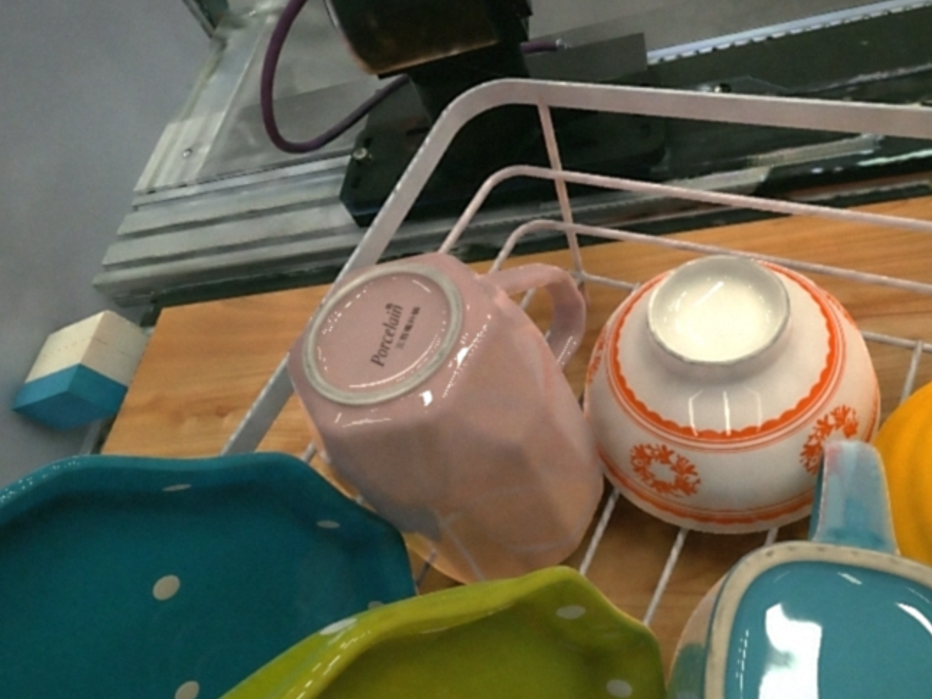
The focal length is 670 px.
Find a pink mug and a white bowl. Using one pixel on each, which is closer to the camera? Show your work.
Pink mug: pixel (400, 357), depth: about 18.0 cm
White bowl: pixel (750, 416), depth: about 21.9 cm
Comparison: 18.0 < 21.9
Closer to the camera: pink mug
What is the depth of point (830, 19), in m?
0.407
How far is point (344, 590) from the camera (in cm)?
22.5
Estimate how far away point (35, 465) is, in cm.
43.7
